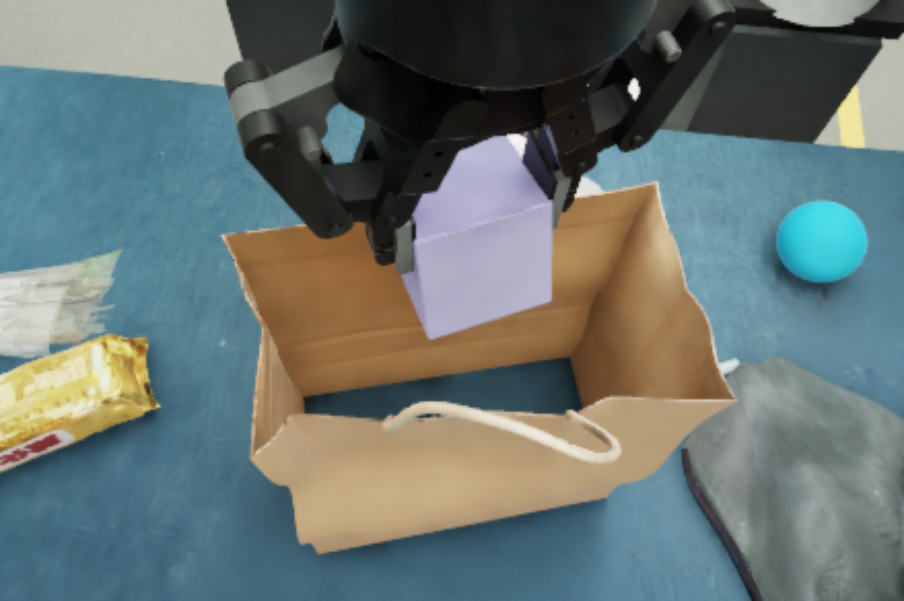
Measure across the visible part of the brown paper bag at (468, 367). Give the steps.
True size ≈ 20.5 cm
Endpoints: (255, 395), (712, 336)
Size in pixels = √((712 - 255)² + (395 - 336)²) = 461 px
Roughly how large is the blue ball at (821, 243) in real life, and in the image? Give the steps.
True size ≈ 6.0 cm
Endpoints: (821, 201), (821, 281)
Size in pixels = 281 - 201 = 80 px
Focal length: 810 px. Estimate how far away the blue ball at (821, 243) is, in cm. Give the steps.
Depth = focal length × true size / size in pixels = 810 × 6.0 / 80 = 60.8 cm
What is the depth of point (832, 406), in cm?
56.5
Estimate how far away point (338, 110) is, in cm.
71.8
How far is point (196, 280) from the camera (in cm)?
63.3
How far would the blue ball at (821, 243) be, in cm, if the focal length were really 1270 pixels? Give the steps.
Depth = focal length × true size / size in pixels = 1270 × 6.0 / 80 = 95.2 cm
